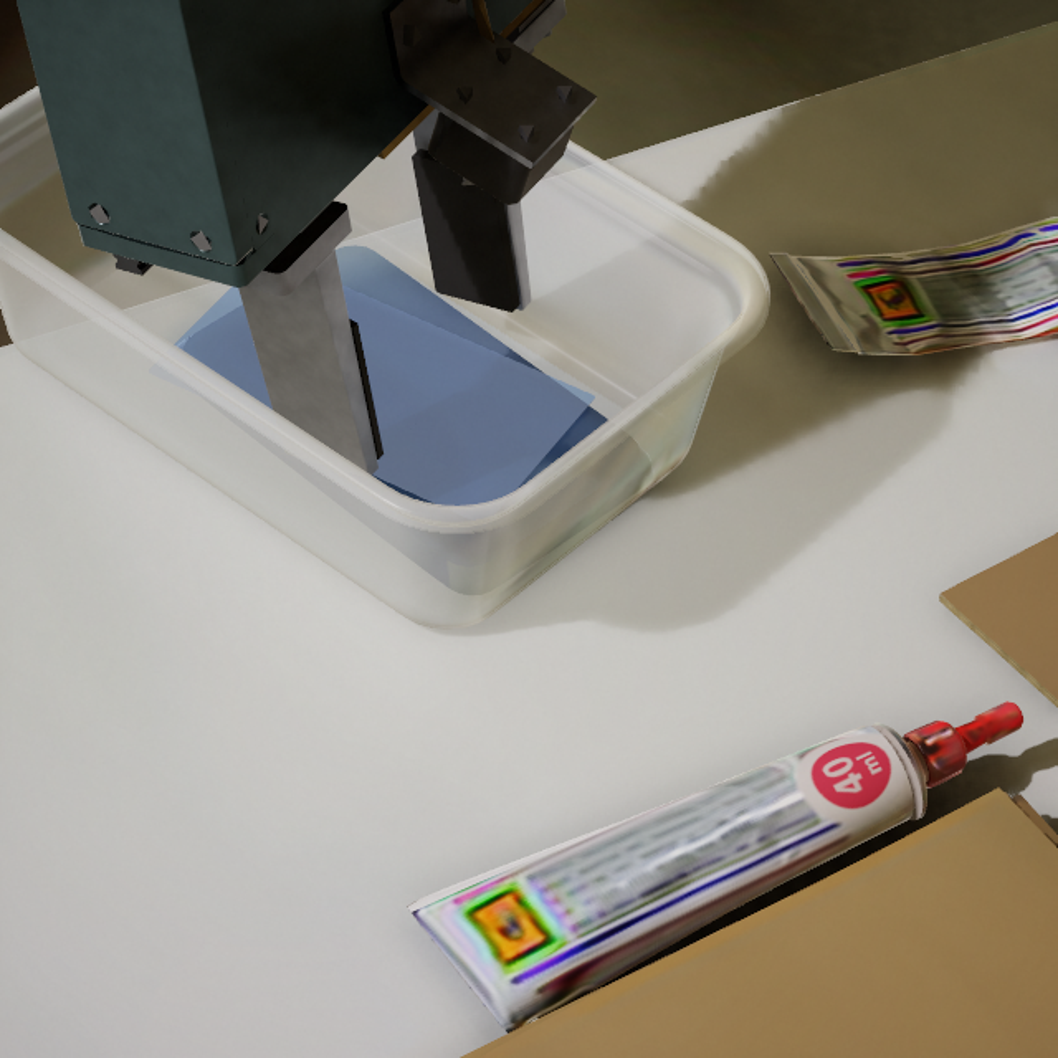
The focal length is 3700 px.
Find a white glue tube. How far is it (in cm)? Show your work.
Location: (557, 918)
Opposite edges: (454, 969), (928, 779)
Span in pixels = √((928 − 454)² + (969 − 779)²) = 511 px
Actual span ≈ 11.2 cm
Distance = focal length × actual span / span in pixels = 3700 × 11.2 / 511 = 81.1 cm
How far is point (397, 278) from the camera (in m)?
0.920
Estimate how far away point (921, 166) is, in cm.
97.4
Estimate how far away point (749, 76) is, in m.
2.215
